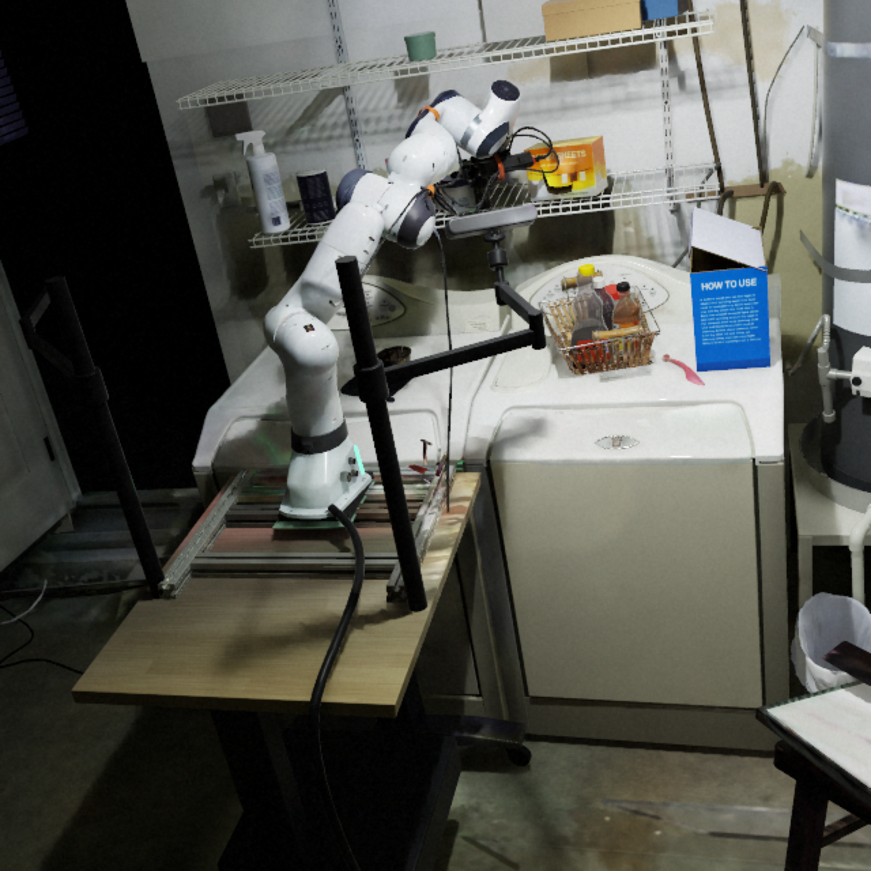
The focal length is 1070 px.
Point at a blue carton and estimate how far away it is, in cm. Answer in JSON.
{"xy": [726, 267], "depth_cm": 257.3}
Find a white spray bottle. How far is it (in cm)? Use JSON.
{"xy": [275, 207], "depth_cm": 286.0}
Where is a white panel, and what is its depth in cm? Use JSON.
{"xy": [576, 490], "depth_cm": 234.8}
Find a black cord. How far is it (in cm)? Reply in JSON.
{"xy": [315, 735], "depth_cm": 174.4}
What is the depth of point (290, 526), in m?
2.21
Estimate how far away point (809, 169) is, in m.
2.82
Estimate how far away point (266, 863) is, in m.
2.01
